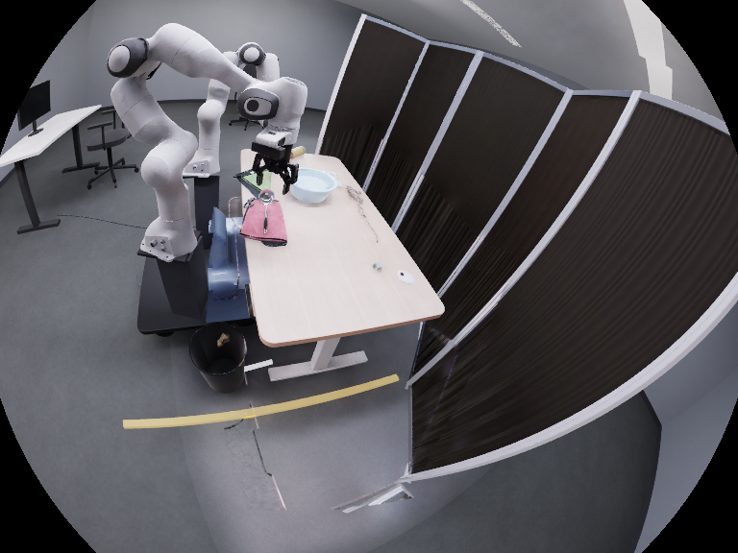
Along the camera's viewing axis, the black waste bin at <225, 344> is 114.0 cm out.
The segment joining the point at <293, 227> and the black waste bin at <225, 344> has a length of 66.0 cm.
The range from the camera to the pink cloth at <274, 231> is 97.6 cm.
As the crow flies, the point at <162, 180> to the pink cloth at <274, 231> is 49.9 cm.
